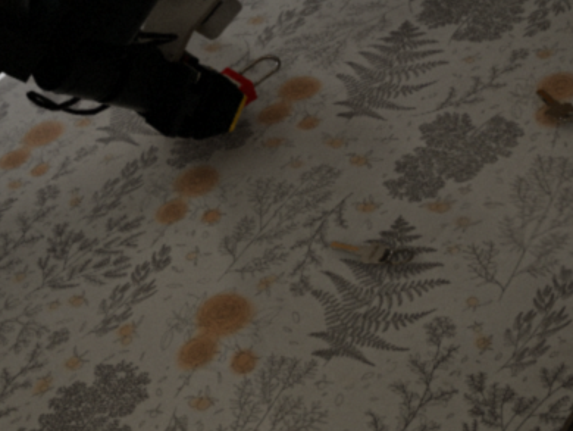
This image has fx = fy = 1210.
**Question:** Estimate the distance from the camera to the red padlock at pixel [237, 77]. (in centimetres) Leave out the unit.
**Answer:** 110.0

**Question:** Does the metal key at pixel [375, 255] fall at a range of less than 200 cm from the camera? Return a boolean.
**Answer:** true

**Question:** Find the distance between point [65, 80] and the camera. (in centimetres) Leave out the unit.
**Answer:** 94.2

